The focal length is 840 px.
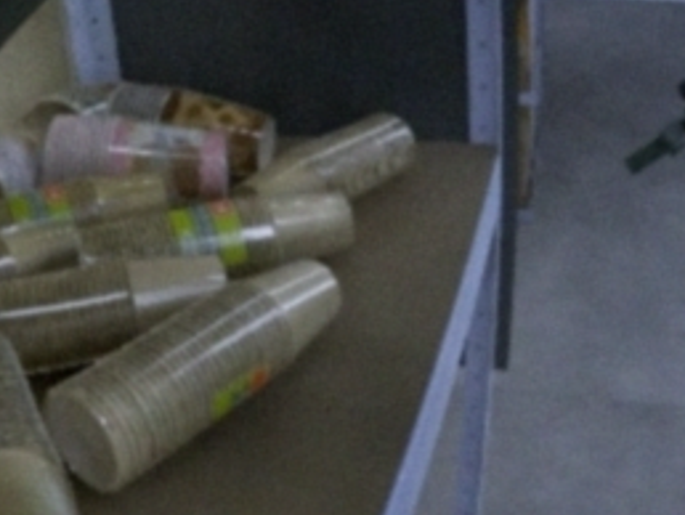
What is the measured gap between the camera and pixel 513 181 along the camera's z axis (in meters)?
0.77

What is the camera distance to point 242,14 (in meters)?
0.78

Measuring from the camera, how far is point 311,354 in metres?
0.45

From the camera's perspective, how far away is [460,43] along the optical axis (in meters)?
0.72

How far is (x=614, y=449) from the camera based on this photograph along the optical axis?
6.067 feet

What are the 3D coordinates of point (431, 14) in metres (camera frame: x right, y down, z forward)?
(0.082, -0.213, 0.722)

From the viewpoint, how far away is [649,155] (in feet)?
3.35

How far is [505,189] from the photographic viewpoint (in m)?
0.78

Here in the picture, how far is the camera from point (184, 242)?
0.48 metres

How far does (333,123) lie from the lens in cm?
79.0

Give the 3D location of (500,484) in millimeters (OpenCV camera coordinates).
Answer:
(352, 484, 1769)
